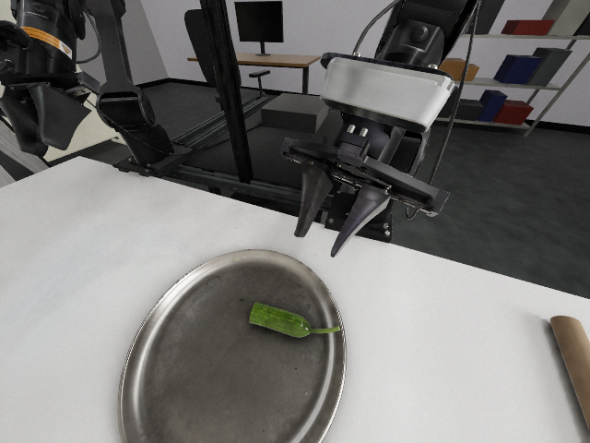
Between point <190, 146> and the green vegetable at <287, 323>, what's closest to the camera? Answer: The green vegetable at <287, 323>
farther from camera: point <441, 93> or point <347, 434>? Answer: Point <347, 434>
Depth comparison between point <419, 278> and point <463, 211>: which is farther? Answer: Point <463, 211>
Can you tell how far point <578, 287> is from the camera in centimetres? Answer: 111 cm
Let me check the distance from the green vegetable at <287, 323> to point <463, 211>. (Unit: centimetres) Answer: 187 cm
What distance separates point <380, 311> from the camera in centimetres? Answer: 29 cm
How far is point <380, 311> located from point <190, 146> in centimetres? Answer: 69 cm
